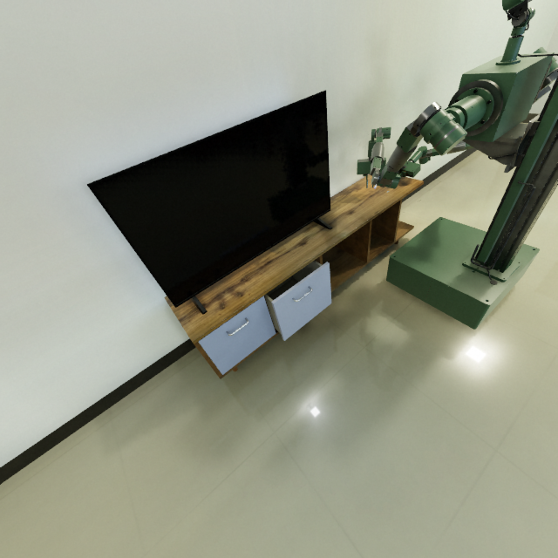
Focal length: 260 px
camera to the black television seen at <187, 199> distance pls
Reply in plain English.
About 94.0 cm from the camera.

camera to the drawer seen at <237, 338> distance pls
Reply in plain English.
About 120.2 cm from the camera.

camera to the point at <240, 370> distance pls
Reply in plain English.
About 140.1 cm from the camera.

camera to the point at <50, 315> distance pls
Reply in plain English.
About 99.9 cm from the camera.

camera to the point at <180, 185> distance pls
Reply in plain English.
About 90.2 cm from the camera.

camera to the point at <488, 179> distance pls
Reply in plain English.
About 228.0 cm from the camera.

